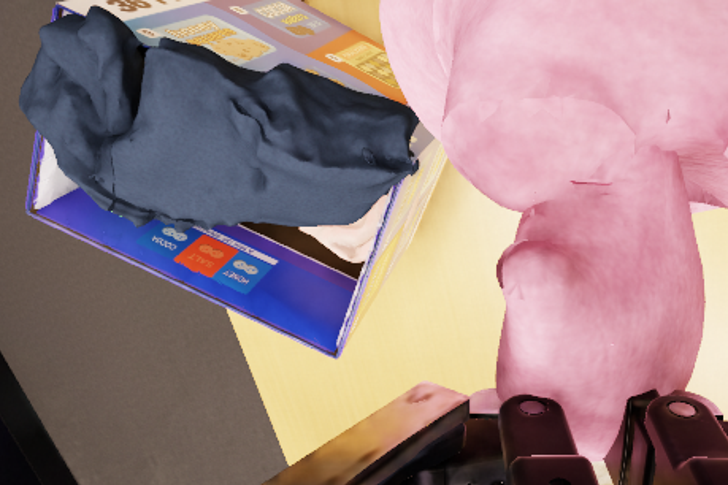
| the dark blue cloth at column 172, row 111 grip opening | 10.6 cm. |
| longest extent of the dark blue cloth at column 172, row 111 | 21.9 cm. |
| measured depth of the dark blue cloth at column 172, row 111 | 38.0 cm. |
